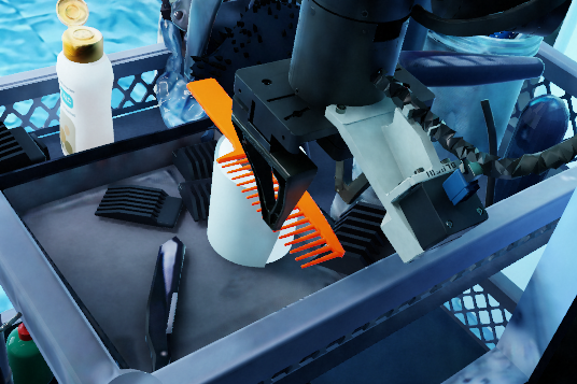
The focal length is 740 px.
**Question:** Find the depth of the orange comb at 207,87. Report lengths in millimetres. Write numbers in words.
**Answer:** five hundred seventy-three millimetres

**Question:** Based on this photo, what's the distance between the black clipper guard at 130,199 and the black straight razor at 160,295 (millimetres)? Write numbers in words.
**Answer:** one hundred two millimetres

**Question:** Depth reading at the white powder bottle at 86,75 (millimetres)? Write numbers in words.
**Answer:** five hundred sixty-two millimetres

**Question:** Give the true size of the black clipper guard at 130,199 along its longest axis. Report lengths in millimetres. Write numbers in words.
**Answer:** sixty-two millimetres

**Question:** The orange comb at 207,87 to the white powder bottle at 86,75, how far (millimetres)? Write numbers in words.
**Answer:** ninety-one millimetres

